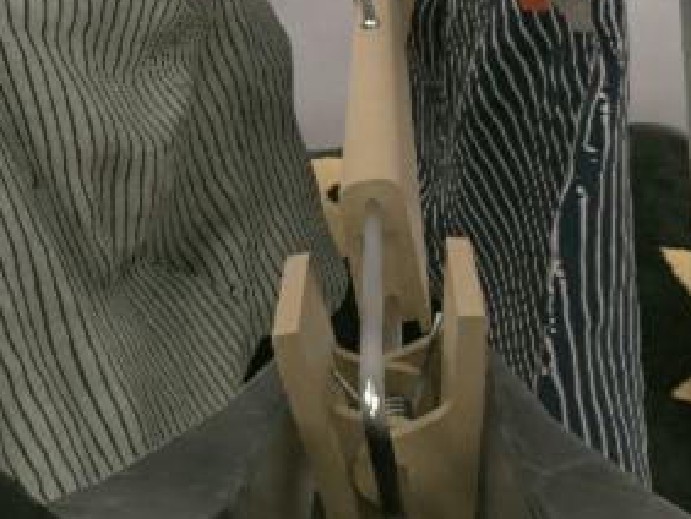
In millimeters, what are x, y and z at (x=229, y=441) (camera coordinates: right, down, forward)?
(-12, 18, 100)

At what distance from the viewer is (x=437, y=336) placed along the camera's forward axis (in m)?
0.127

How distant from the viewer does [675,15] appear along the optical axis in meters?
0.632

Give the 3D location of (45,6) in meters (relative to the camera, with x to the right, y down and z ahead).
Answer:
(-0.092, -0.078, 0.290)

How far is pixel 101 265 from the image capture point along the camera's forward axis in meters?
0.343

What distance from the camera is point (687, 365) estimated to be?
1.575ft

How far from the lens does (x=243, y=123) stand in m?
0.434

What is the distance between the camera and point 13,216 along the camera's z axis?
296 mm

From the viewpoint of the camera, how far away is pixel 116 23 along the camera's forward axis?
319 millimetres

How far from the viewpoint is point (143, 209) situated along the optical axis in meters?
0.349

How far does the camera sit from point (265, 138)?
46.3 centimetres
